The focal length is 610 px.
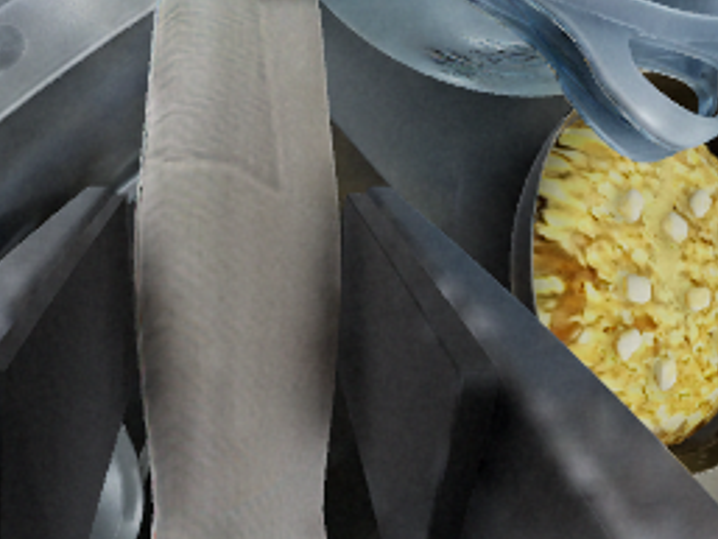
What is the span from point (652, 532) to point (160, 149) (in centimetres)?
7.5

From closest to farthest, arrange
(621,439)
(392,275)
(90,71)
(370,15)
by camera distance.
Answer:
(621,439) → (392,275) → (370,15) → (90,71)

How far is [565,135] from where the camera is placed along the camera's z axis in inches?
15.52

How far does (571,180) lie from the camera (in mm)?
380

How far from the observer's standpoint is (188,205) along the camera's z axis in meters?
0.078

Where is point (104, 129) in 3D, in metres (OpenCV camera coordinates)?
(-0.215, -0.121, 0.478)

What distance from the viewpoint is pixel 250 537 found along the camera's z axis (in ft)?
0.225

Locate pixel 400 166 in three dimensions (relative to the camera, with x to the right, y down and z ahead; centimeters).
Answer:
(2.9, -6.8, 40.0)

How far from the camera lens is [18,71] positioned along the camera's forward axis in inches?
13.45

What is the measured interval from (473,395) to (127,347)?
0.057 m

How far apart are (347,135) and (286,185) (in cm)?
32.1

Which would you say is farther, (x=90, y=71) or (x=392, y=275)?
(x=90, y=71)

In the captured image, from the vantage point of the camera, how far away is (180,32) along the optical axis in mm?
84

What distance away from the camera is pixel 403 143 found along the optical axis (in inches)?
15.82

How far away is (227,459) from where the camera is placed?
0.070m

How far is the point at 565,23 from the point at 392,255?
18.6cm

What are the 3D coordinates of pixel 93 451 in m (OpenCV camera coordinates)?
(-0.029, 0.020, 0.060)

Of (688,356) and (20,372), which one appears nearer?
(20,372)

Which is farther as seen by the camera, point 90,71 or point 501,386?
point 90,71

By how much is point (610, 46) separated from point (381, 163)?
204 mm

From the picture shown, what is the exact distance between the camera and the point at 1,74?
338 millimetres

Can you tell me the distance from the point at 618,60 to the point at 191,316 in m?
0.203

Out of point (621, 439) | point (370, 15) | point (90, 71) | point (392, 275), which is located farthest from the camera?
point (90, 71)
